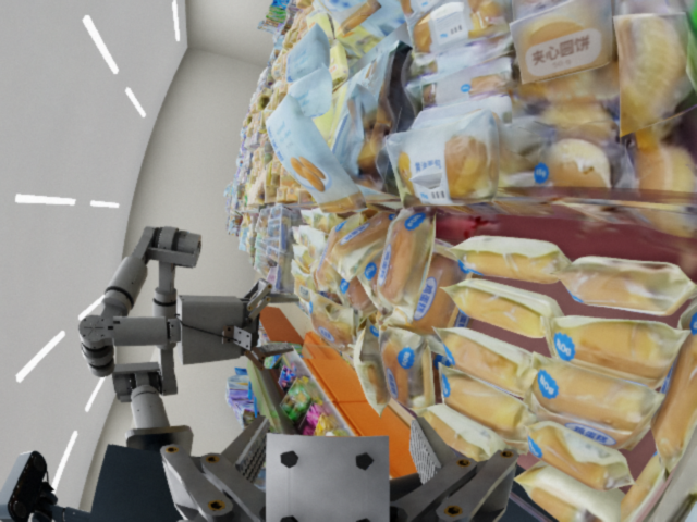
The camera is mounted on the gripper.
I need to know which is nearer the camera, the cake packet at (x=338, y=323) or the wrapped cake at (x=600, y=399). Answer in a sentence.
The closer one is the wrapped cake.
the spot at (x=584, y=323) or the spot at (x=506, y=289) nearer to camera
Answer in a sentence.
The nearer one is the spot at (x=584, y=323).
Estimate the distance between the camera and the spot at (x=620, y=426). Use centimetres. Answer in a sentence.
It's 15.4 cm away.
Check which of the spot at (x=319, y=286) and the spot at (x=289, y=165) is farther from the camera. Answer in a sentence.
The spot at (x=319, y=286) sits farther back.
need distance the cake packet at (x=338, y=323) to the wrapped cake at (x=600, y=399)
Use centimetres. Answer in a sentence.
My estimate is 39.9 cm.
